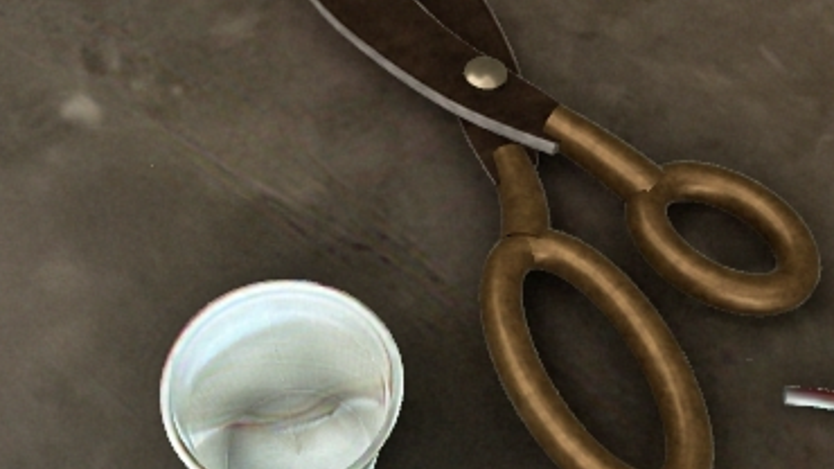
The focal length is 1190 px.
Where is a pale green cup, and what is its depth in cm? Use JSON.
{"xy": [242, 416], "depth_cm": 30.2}
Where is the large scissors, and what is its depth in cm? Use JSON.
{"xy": [442, 14], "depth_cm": 36.6}
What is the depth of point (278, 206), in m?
0.341
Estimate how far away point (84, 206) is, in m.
0.343
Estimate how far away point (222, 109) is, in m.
0.359
